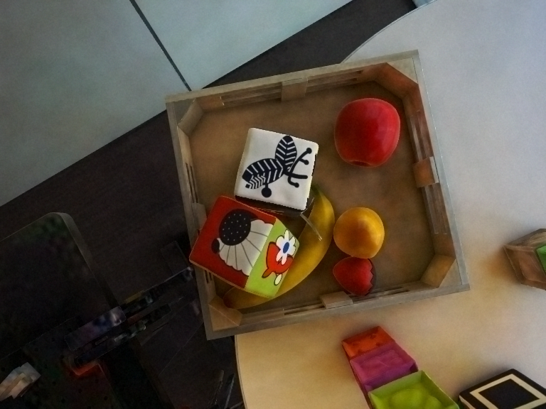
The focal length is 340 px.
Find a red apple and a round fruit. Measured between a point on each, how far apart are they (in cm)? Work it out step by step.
Red apple: pixel (372, 136), depth ≈ 36.4 cm
Round fruit: pixel (356, 235), depth ≈ 37.3 cm
Difference in the image plane ≈ 10.7 cm
Depth difference = 37.3 - 36.4 = 0.9 cm
Straight-line distance = √(difference in the image plane² + depth difference²) = √(10.7² + 0.9²) = 10.7 cm
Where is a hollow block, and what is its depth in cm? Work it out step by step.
Position in the image: (530, 277)
Opposite edges: (524, 235), (524, 285)
Apparent span = 285 - 235 = 50 px
Real span ≈ 6.2 cm
Distance = focal length · real span / apparent span = 340 · 6.2 / 50 = 42.2 cm
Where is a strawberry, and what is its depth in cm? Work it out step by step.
Position in the image: (363, 279)
Opposite edges: (342, 259), (372, 289)
Apparent span = √((372 - 342)² + (289 - 259)²) = 42 px
Real span ≈ 4.8 cm
Distance = focal length · real span / apparent span = 340 · 4.8 / 42 = 38.9 cm
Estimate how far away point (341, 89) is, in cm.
44.4
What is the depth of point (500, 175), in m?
0.441
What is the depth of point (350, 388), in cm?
42.8
